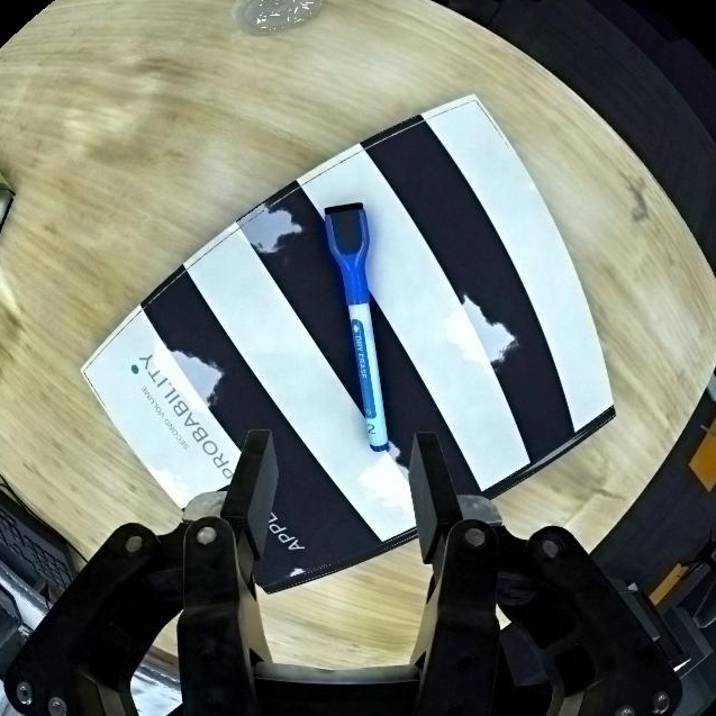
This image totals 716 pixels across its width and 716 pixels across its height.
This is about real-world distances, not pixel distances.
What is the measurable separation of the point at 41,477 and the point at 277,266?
0.33m

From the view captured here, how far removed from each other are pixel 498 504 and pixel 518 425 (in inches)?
3.34

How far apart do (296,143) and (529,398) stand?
0.635ft

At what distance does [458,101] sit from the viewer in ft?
0.43

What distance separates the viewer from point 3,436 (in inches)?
7.82

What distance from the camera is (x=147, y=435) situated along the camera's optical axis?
0.565ft

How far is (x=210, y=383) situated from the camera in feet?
0.54

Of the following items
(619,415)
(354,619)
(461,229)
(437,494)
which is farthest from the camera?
(354,619)

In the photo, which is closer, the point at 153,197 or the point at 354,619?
the point at 153,197

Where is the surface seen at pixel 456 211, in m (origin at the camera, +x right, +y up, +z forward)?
(0.048, 0.071, 0.146)

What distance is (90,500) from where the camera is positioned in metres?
0.21

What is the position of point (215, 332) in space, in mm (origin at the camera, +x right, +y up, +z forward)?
(-73, 14, 159)

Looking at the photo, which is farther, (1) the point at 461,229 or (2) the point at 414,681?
(1) the point at 461,229

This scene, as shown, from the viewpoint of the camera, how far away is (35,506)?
21.9cm

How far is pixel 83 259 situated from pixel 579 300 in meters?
0.31

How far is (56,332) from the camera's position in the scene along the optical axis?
0.18 metres

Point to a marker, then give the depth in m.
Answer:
(355, 313), 0.149 m

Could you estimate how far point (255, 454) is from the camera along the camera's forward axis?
9.1 cm
